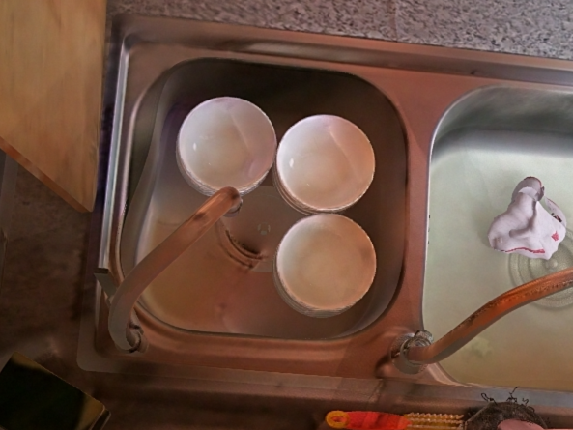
The wooden cutting board @ <11, 20> and the steel tap @ <412, 354> sit about 511mm from each other.
The wooden cutting board @ <11, 20> sits 989mm from the camera.
In this image, the depth of the steel double sink @ <425, 97> is roughly 1370mm.
In this image, the depth of the steel tap @ <412, 354> is roughly 1183mm.
The depth of the spot at <120, 172> is 1317mm.
Of the spot at <369, 272> and the spot at <445, 341>, the one with the larger depth is the spot at <369, 272>.
